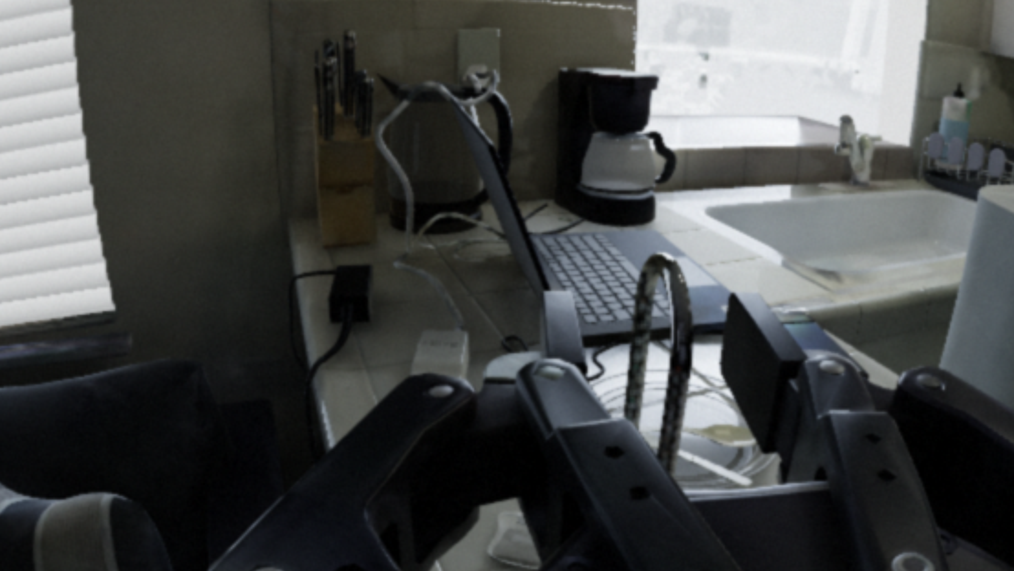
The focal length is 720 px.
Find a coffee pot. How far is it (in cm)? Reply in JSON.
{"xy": [632, 174], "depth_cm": 112.9}
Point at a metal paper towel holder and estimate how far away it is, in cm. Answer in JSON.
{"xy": [667, 273], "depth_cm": 15.7}
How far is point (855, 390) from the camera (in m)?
0.113
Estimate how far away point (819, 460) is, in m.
0.099
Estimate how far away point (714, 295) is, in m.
0.825
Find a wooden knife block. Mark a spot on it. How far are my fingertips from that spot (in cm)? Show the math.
Where the fingertips would meet: pixel (648, 329), depth ≈ 16.7 cm
Wooden knife block: pixel (346, 167), depth ≈ 101.5 cm
Ahead = object depth - fingertip depth = 101.5 - 16.7 = 84.8 cm
Right of the fingertips ≈ -27.6 cm
Down from the fingertips ≈ -17.3 cm
Straight-line distance = √(ahead² + right² + down²) = √(84.8² + (-27.6)² + (-17.3)²) = 90.8 cm
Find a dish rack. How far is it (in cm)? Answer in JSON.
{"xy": [963, 182], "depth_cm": 159.4}
